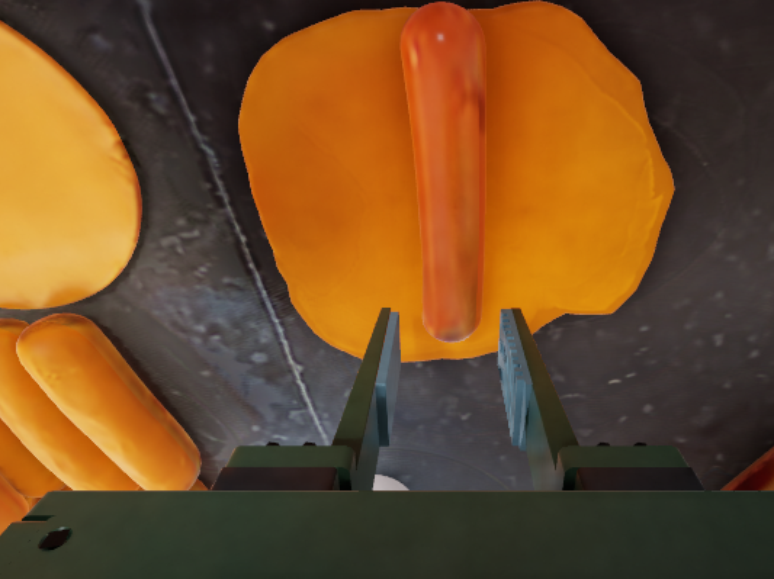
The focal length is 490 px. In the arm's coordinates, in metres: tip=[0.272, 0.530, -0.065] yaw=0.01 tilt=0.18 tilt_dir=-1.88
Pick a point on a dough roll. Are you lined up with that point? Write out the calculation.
Dough roll: pixel (121, 415)
Going straight down, the gripper lands at: (451, 327)
Offset right in the image: about -0.161 m
Offset up in the image: about -0.068 m
Image right, in the arm's axes = (cos(yaw), sin(yaw)) = (cos(0.01), sin(0.01)) = (1.000, 0.010)
Image up, in the arm's axes = (-sin(yaw), cos(yaw)) = (-0.010, 1.000)
Move = offset right * image right + offset up * image up = -0.161 * (1.000, 0.010) + (-0.068) * (-0.010, 1.000) = (-0.160, -0.070) m
Goal = tip + move = (0.272, 0.530) + (-0.160, -0.070) = (0.112, 0.460) m
Distance to move = sqrt((-0.160)^2 + (-0.070)^2) = 0.175 m
Lined up (within 0.02 m)? 0.175 >= 0.02, so no
